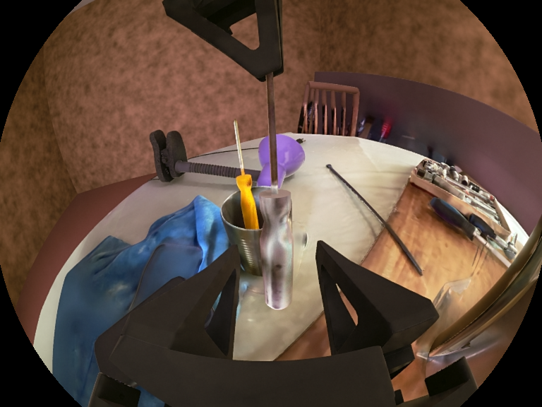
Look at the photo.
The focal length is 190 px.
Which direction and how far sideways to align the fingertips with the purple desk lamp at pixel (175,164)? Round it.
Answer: left 22 cm
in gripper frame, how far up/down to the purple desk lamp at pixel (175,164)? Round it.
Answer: down 3 cm
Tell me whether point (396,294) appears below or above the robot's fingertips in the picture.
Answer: below
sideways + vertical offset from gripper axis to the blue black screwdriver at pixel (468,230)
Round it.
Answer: right 37 cm; down 7 cm
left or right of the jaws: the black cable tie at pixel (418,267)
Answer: right
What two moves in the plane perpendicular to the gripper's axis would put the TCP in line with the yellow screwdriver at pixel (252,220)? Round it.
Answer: left 3 cm; down 5 cm
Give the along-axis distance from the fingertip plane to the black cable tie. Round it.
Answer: 4 cm
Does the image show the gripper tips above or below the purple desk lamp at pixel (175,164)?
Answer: below
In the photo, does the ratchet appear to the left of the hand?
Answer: no
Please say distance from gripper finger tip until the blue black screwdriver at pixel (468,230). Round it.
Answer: 38 cm
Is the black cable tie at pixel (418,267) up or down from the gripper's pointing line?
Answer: down
